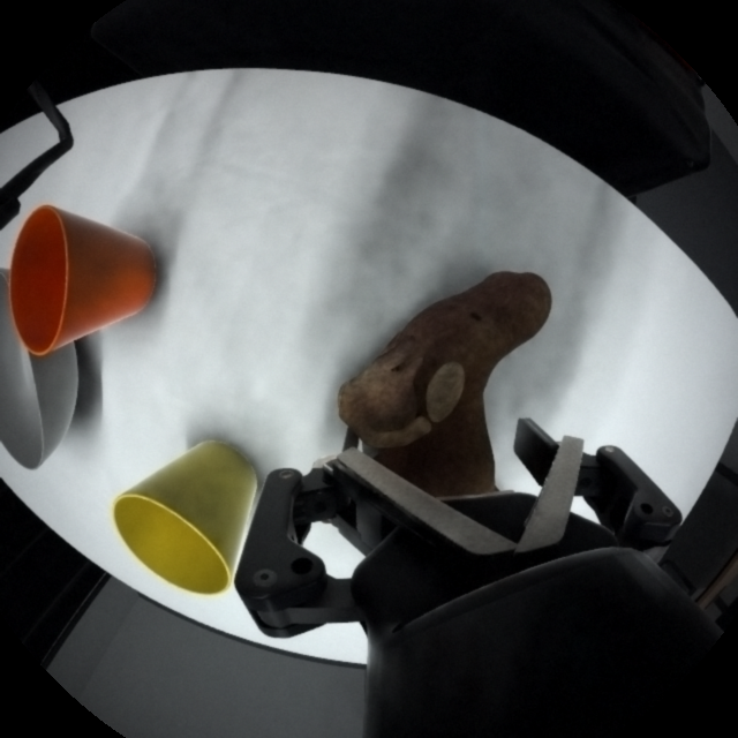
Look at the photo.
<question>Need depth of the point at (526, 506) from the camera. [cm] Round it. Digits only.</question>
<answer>8</answer>
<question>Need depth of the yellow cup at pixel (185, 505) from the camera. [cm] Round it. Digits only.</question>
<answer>12</answer>
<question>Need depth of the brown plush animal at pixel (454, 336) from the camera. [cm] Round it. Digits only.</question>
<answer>12</answer>
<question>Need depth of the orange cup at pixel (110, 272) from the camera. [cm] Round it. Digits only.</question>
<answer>11</answer>
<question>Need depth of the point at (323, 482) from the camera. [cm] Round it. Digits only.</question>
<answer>11</answer>
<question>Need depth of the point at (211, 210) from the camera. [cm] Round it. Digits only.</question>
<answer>15</answer>
